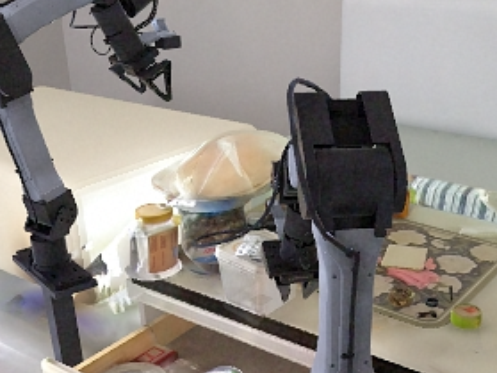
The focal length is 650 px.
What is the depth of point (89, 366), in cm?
123.1
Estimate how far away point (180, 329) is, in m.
1.434
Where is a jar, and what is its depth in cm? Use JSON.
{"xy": [161, 220], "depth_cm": 118.1}
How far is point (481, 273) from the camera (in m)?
1.265
